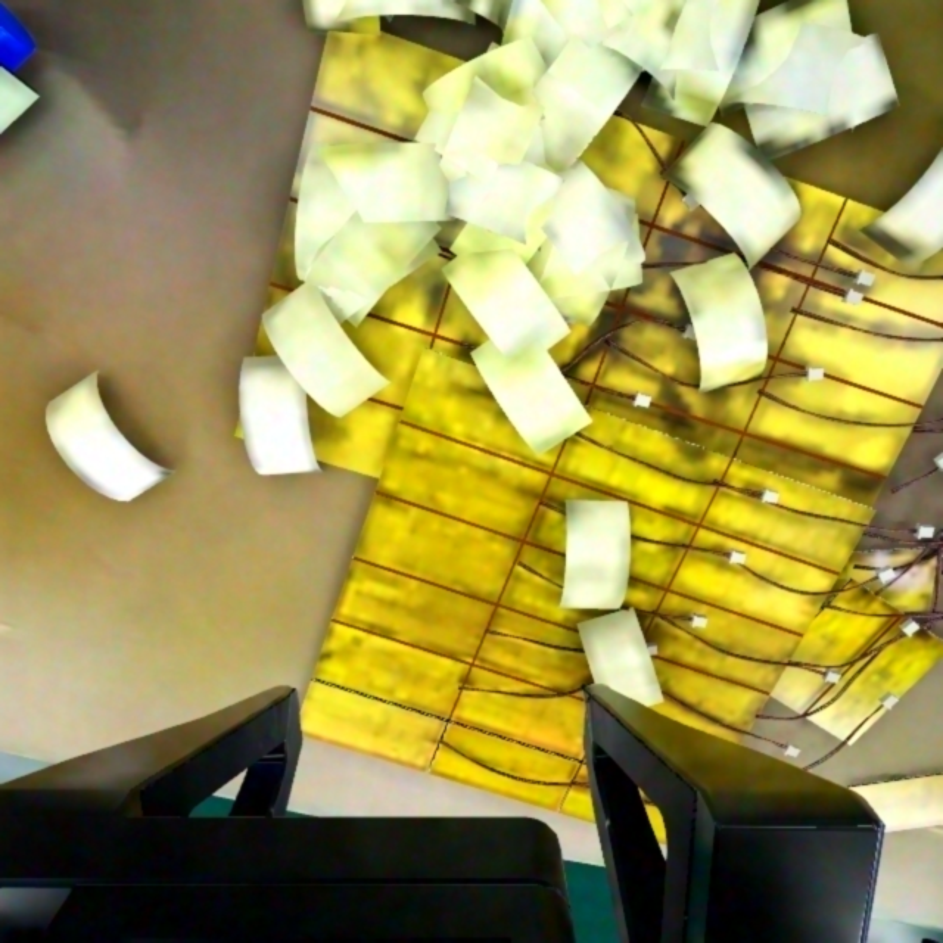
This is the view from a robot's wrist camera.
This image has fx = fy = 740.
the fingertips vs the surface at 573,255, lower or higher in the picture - Lower.
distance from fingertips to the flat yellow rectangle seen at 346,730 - 10.9 cm.
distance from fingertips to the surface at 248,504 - 10.5 cm.
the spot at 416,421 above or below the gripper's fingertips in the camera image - Above.
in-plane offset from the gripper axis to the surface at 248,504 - Left by 6.3 cm; up by 2.2 cm.
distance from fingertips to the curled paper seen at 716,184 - 14.7 cm.
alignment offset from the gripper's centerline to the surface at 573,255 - Right by 3.3 cm; up by 9.5 cm.
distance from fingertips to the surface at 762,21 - 18.1 cm.
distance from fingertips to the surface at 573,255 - 11.7 cm.
